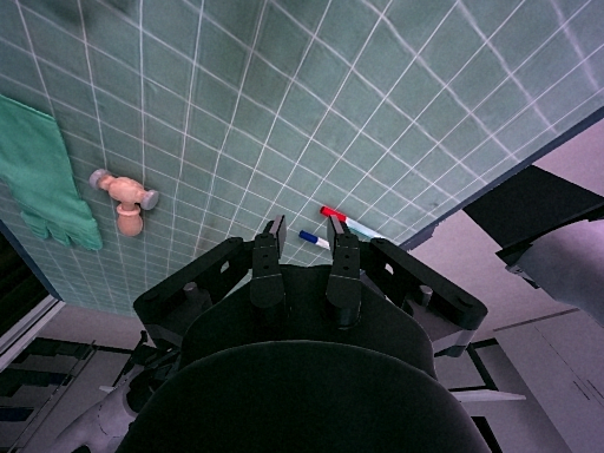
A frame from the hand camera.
| straight-line distance the surface at x=27, y=256 to the wooden toy hammer seen at x=99, y=179 (cm) | 43 |
| nearer item, the green rubber glove seen at x=45, y=190 vs the surface at x=543, y=186 | green rubber glove seen at x=45, y=190 |
| depth to the wooden toy hammer seen at x=99, y=179 (cm) | 25 |
